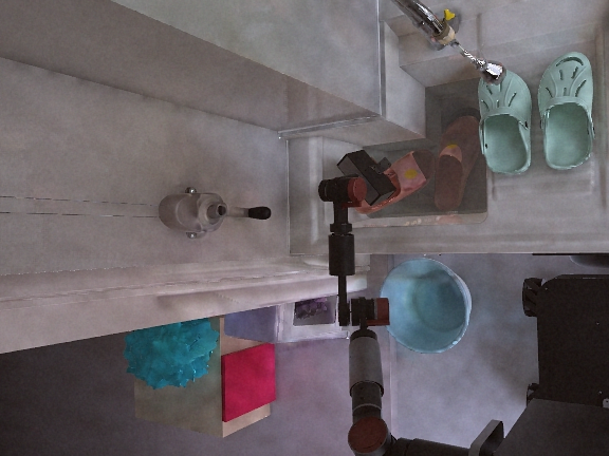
- Tell me the distance between the camera and the flat red box at <254, 386>.
- ~2.48 m
- Work out how far the light green clog at <575, 120> is from the tap spout at <443, 33>.
- ~0.37 m
- What's the distance from my viewpoint to the light green clog at <575, 120>?
- ~0.99 m
